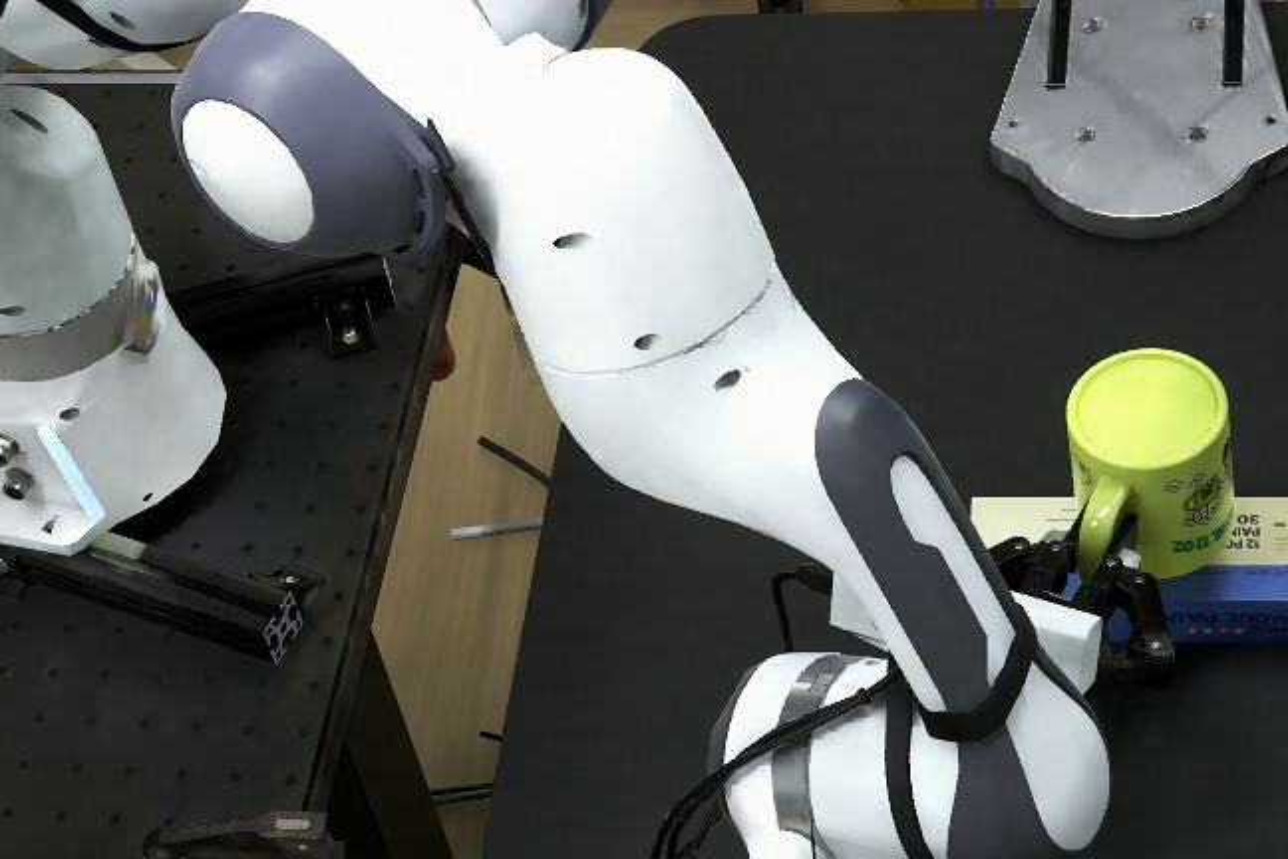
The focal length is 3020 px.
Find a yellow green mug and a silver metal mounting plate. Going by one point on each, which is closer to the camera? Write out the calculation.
Yellow green mug: pixel (1122, 432), depth: about 159.2 cm
Silver metal mounting plate: pixel (1177, 136), depth: about 191.4 cm
Compare the depths: 159.2 < 191.4
Closer: yellow green mug
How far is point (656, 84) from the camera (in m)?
1.203
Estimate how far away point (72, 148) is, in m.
1.538
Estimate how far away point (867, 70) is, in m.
2.030
